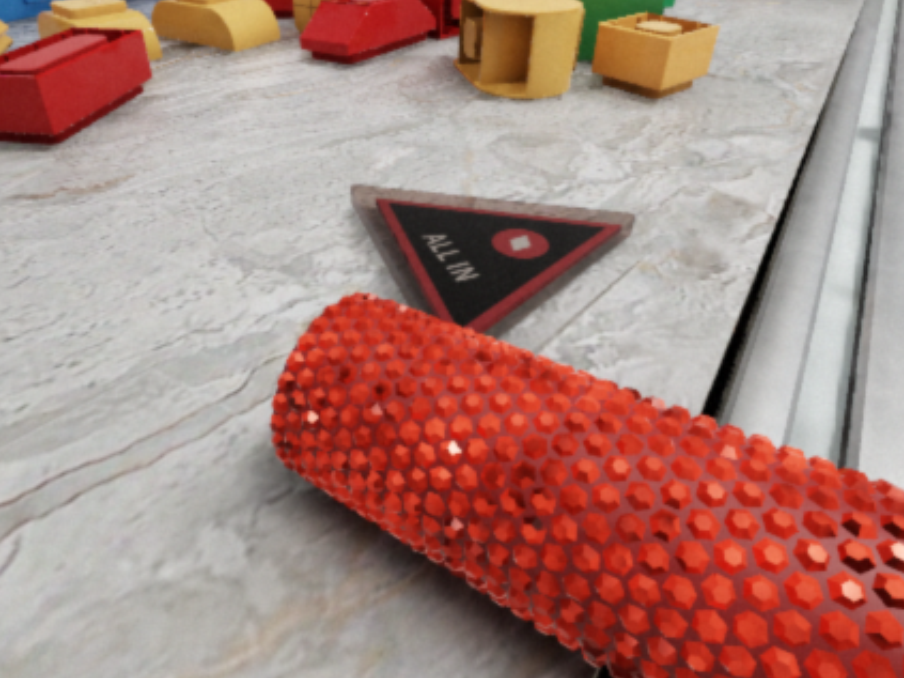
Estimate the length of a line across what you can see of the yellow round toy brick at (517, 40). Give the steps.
Actual size ≈ 4.9 cm
Edge pixels: (459, 37), (578, 44)
Size in pixels = √((578 - 459)² + (44 - 37)²) = 119 px
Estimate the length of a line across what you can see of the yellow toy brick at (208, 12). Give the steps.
Actual size ≈ 6.4 cm
Edge pixels: (156, 2), (277, 26)
Size in pixels = √((277 - 156)² + (26 - 2)²) = 123 px
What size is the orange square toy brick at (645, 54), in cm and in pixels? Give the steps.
Actual size ≈ 4.4 cm
Edge pixels: (596, 45), (709, 66)
Size in pixels = √((709 - 596)² + (66 - 45)²) = 115 px
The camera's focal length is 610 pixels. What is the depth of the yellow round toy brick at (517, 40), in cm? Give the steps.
Distance = focal length × actual size / size in pixels = 610 × 4.9 / 119 = 25.1 cm
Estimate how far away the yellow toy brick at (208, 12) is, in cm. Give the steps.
Distance = focal length × actual size / size in pixels = 610 × 6.4 / 123 = 31.7 cm
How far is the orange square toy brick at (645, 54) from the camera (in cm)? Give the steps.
Distance = focal length × actual size / size in pixels = 610 × 4.4 / 115 = 23.3 cm
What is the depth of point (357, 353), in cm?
7.6
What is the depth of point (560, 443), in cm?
6.2
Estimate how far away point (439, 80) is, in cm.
26.1
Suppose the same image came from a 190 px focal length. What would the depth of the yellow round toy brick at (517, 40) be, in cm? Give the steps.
Distance = focal length × actual size / size in pixels = 190 × 4.9 / 119 = 7.8 cm
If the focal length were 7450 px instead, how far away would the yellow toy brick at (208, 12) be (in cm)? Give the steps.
Distance = focal length × actual size / size in pixels = 7450 × 6.4 / 123 = 387.6 cm
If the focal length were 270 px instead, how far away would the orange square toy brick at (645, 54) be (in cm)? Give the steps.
Distance = focal length × actual size / size in pixels = 270 × 4.4 / 115 = 10.3 cm
